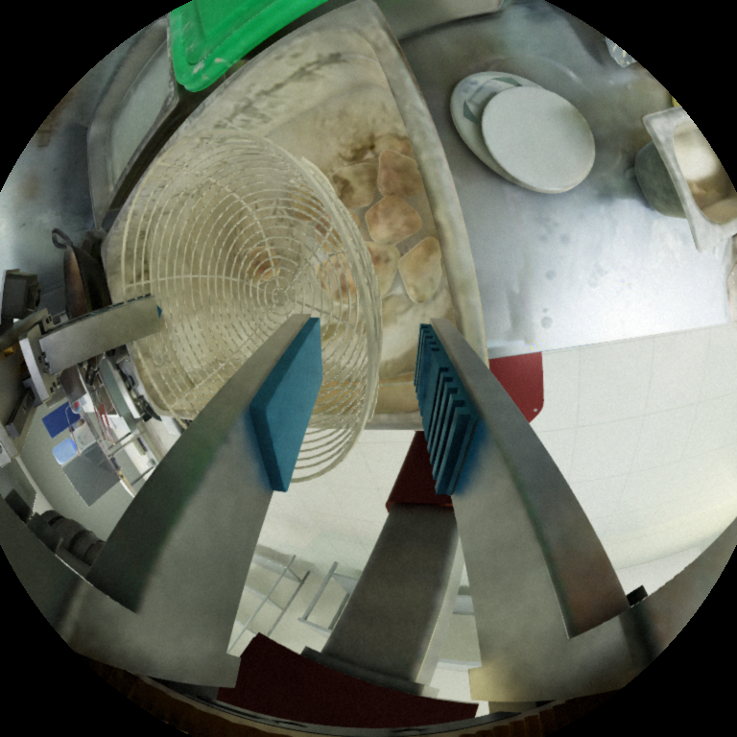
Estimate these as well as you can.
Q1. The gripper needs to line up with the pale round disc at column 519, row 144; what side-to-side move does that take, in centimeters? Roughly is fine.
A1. Right by 13 cm

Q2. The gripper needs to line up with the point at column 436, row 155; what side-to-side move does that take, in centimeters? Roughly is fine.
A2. Right by 3 cm

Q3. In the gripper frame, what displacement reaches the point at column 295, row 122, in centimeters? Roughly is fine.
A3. Left by 8 cm, up by 17 cm, forward by 22 cm

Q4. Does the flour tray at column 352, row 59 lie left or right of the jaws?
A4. Left

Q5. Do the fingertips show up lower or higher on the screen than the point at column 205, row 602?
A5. Higher

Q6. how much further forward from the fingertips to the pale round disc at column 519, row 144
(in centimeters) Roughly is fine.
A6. 16 cm

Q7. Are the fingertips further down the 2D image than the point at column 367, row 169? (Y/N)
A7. Y

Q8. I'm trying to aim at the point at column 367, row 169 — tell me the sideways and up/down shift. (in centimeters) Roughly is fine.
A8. Left by 1 cm, up by 9 cm

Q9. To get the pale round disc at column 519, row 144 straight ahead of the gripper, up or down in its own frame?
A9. Up

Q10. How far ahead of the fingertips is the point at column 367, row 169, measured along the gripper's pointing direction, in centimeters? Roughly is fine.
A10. 17 cm

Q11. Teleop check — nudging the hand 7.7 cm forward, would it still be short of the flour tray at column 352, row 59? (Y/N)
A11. Y

